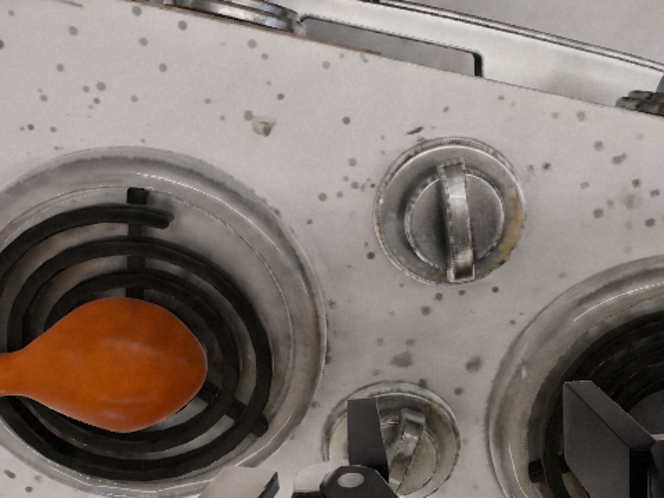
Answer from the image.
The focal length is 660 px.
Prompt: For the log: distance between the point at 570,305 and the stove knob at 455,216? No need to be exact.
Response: Close to 6 centimeters.

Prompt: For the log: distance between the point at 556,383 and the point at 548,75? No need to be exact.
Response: Close to 18 centimeters.

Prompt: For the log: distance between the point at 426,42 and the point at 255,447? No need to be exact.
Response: Close to 22 centimeters.

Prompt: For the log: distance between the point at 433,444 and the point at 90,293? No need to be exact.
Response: Close to 13 centimeters.

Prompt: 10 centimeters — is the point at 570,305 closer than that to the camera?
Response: No

